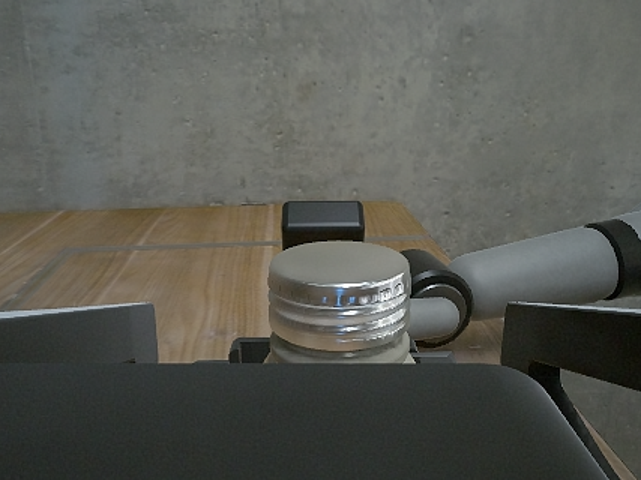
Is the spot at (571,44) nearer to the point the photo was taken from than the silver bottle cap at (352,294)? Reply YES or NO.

NO

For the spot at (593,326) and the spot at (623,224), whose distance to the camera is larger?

The spot at (623,224)

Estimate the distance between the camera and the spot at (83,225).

Around 35.5 inches

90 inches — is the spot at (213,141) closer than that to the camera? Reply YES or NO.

YES

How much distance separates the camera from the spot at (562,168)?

Around 40.9 inches

